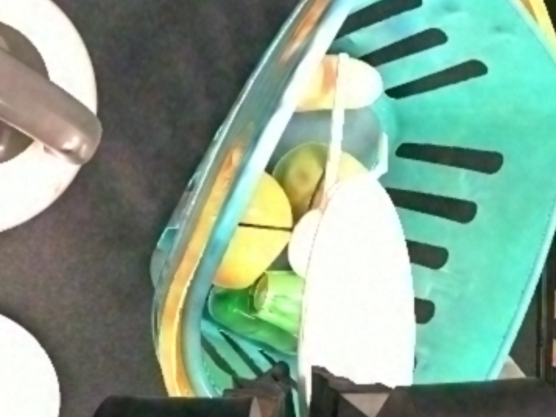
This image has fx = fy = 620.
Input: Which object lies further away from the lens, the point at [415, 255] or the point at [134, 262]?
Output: the point at [415, 255]
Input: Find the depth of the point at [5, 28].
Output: 206 mm
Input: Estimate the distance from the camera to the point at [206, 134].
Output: 339 mm
